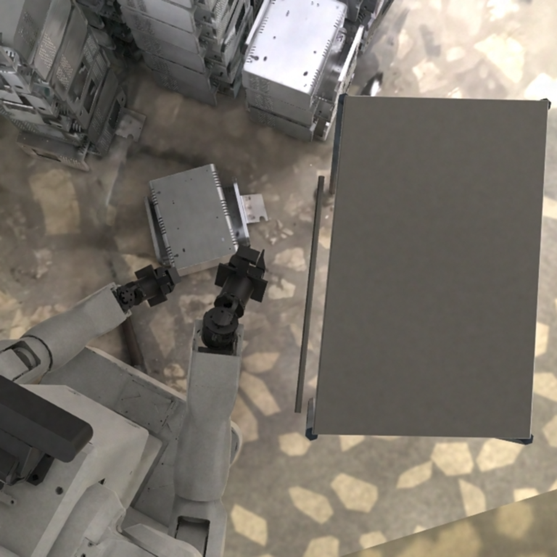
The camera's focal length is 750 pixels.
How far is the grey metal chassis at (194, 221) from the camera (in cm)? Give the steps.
Real span: about 26.7 cm
Endpoints: (181, 172), (208, 268)
Span in the image = sqrt((208 - 181)^2 + (268 - 172)^2) = 100 px
Depth = focal length * real span / span in the image = 750 * 26.7 / 100 = 200.2 cm
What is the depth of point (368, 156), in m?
1.311
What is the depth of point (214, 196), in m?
2.000
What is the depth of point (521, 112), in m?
1.328
